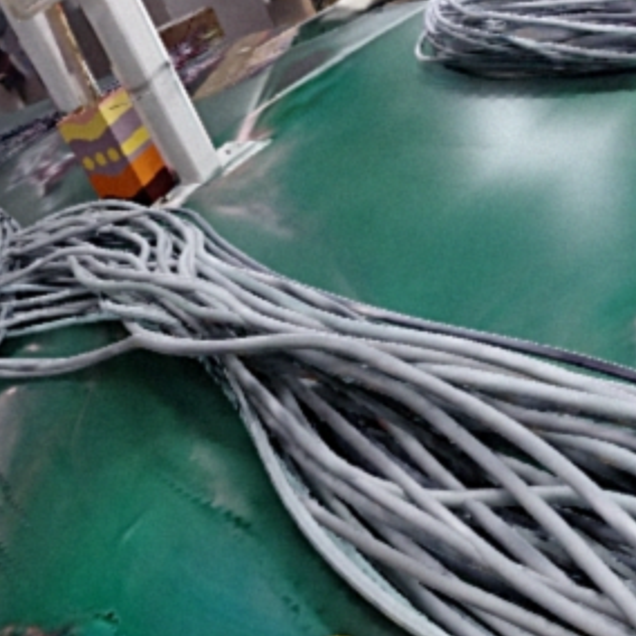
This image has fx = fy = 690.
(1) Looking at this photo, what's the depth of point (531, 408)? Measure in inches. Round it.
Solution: around 10 inches
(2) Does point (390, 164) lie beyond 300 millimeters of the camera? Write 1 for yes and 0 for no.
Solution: 1
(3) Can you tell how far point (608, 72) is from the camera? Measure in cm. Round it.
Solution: around 53 centimeters
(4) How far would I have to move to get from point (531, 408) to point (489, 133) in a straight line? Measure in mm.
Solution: around 347 millimeters
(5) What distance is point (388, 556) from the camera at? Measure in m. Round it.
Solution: around 0.24 meters
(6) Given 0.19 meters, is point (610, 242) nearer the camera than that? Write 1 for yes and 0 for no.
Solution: 0
